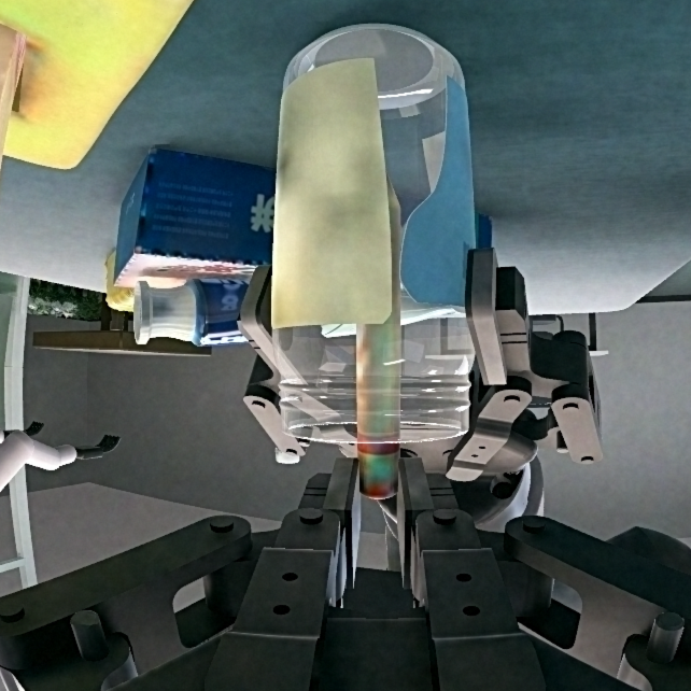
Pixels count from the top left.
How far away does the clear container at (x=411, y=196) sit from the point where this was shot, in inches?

4.8 inches

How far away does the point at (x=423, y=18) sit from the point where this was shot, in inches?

5.1 inches

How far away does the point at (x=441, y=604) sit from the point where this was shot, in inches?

2.8 inches

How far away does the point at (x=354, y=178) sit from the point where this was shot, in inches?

4.8 inches

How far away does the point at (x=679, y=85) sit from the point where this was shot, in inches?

5.7 inches

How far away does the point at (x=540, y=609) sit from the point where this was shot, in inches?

3.9 inches

